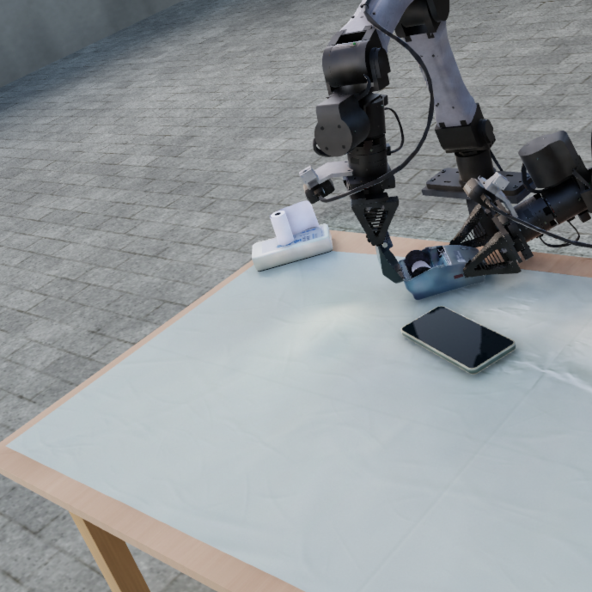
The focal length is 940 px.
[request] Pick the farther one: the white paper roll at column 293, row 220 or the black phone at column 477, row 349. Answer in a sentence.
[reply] That's the white paper roll.
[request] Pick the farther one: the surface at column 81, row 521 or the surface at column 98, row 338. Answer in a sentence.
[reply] That's the surface at column 98, row 338.
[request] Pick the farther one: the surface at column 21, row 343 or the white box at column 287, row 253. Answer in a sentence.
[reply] That's the surface at column 21, row 343.
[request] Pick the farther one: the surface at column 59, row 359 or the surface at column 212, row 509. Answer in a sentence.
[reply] That's the surface at column 59, row 359.
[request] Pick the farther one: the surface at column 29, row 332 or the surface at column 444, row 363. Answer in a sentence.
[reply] That's the surface at column 29, row 332.
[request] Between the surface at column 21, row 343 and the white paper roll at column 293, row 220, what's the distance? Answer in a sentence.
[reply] That's roughly 1.56 metres.
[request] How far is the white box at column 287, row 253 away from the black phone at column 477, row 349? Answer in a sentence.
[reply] My estimate is 0.51 metres.
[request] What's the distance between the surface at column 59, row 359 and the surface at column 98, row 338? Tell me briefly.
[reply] About 0.13 metres apart.
